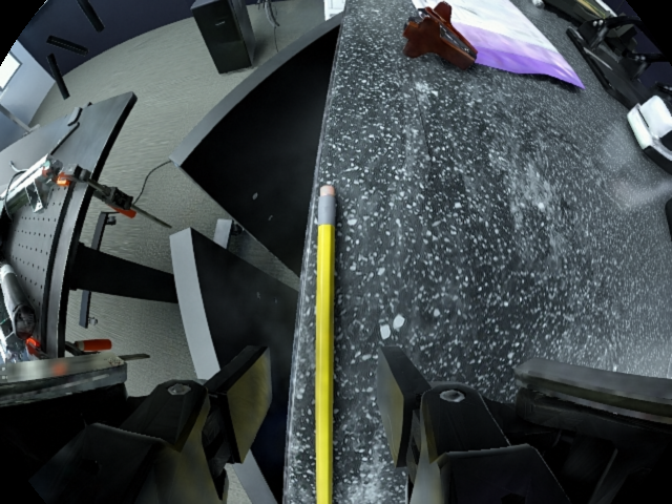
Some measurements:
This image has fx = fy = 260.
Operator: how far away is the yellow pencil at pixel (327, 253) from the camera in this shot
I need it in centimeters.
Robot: 11.0 centimeters
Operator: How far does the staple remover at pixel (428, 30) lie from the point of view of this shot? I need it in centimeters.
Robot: 12.1 centimeters
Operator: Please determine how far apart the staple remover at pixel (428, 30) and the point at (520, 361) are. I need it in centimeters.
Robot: 20.1 centimeters
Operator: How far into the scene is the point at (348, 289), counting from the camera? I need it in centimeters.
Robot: 11.3 centimeters
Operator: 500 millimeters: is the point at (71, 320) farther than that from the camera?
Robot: yes
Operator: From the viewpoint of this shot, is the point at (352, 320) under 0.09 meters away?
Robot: no
